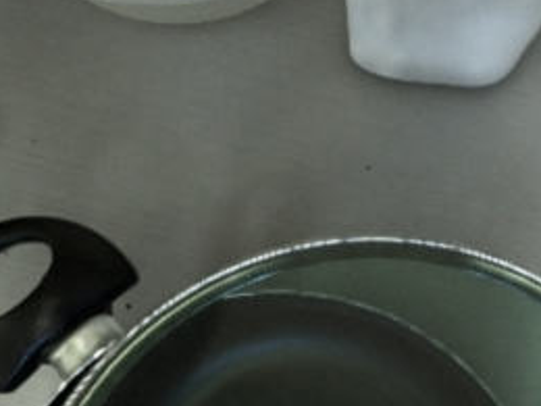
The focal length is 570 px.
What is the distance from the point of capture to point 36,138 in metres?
0.414

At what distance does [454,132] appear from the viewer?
1.188ft

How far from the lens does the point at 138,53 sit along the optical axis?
0.417 meters

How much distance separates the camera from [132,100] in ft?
1.342

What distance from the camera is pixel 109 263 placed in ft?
0.893

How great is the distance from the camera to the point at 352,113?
37.9cm

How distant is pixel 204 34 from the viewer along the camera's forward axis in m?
0.412

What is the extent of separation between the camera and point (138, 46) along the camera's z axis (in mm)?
419

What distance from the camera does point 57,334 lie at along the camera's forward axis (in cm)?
26.7
